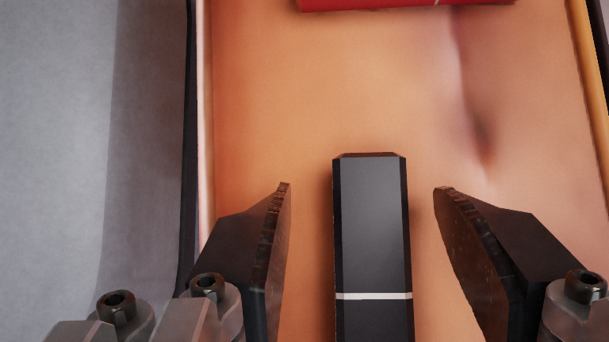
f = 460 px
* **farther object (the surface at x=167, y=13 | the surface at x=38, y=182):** The surface at x=167, y=13.
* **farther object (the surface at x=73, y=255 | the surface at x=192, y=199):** The surface at x=192, y=199.
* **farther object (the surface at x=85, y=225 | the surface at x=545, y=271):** The surface at x=85, y=225.
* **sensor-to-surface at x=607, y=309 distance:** 5.7 cm.
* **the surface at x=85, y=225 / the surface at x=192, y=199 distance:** 18.7 cm.
